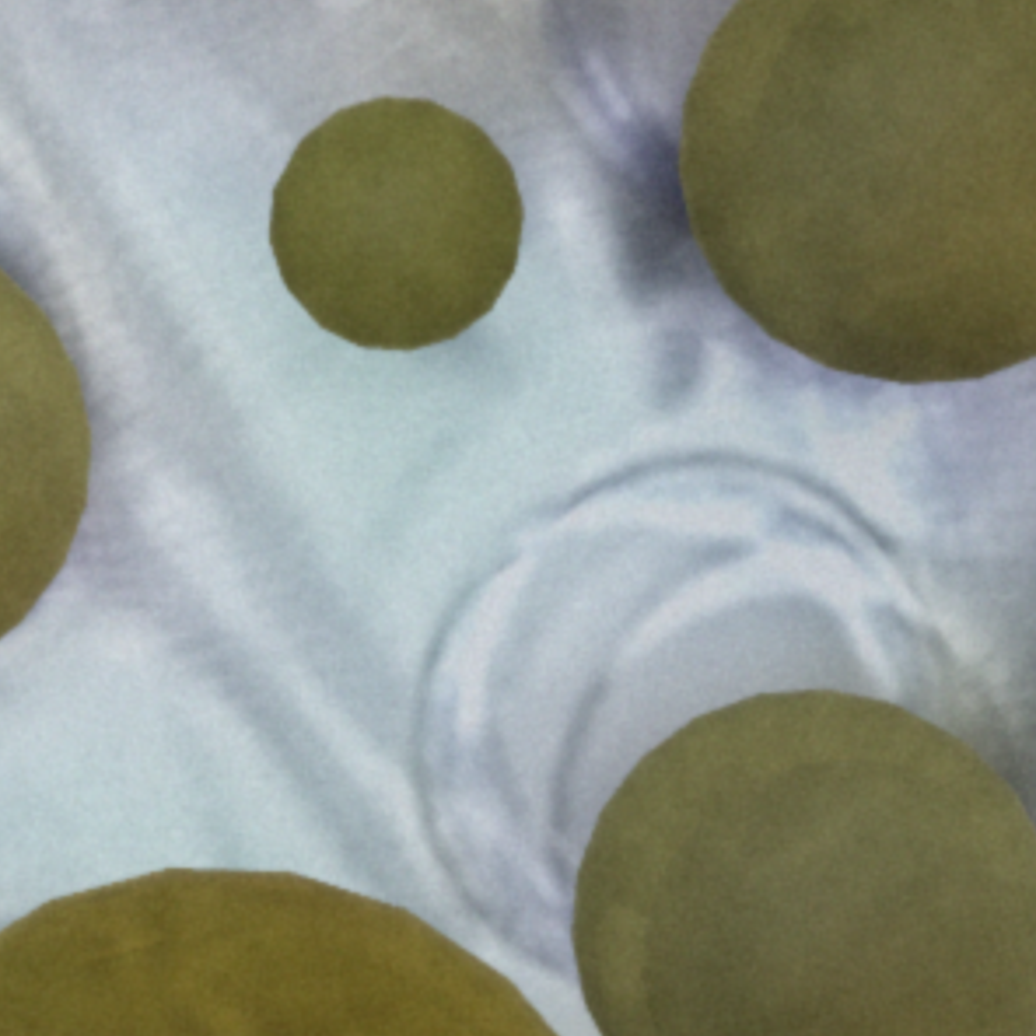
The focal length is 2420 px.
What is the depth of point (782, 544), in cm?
20.3
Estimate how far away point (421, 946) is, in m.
0.106
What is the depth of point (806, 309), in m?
0.175
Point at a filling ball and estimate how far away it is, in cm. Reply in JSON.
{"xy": [439, 229], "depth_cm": 18.0}
